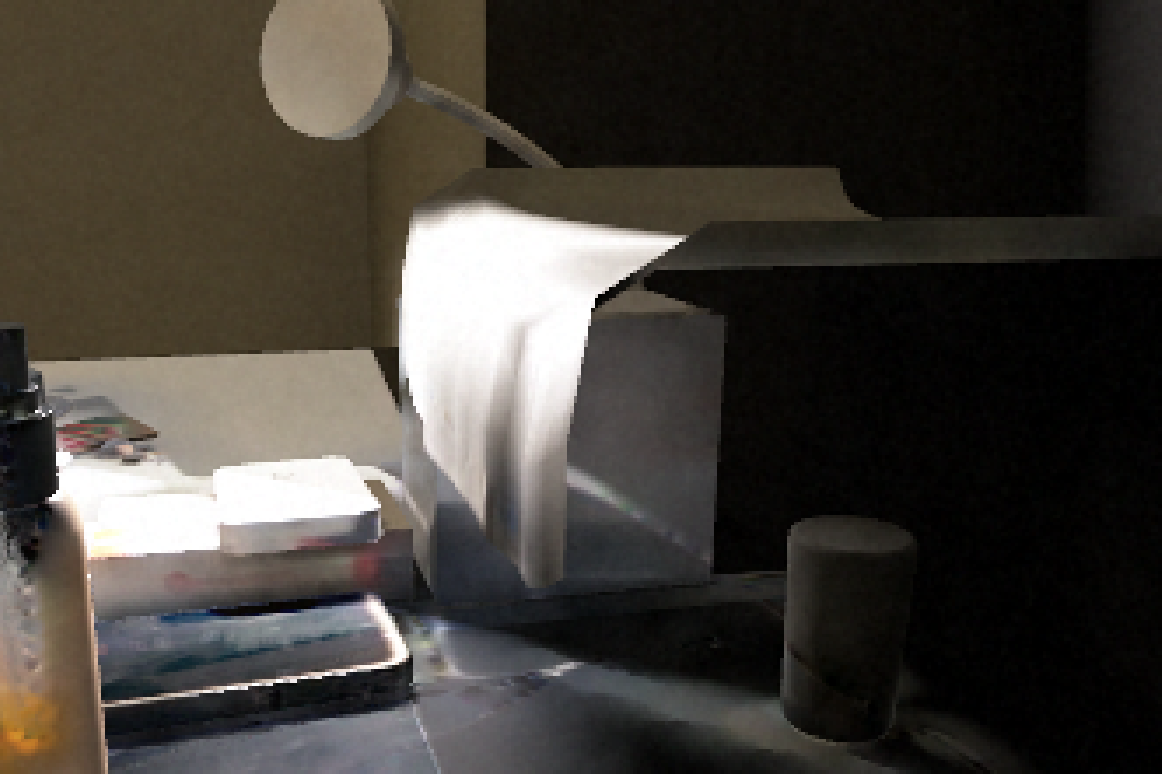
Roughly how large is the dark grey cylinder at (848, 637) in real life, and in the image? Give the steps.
True size ≈ 7.7 cm
Edges: (843, 742), (854, 514)
Apparent size = √((854 − 843)² + (742 − 514)²) = 228 px
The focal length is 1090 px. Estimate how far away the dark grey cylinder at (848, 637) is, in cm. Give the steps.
Depth = focal length × true size / apparent size = 1090 × 7.7 / 228 = 36.8 cm
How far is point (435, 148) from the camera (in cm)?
147.6
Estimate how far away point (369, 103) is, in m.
0.507
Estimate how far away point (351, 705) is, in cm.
39.6
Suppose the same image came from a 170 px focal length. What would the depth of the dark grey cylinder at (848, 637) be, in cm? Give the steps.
Depth = focal length × true size / apparent size = 170 × 7.7 / 228 = 5.7 cm
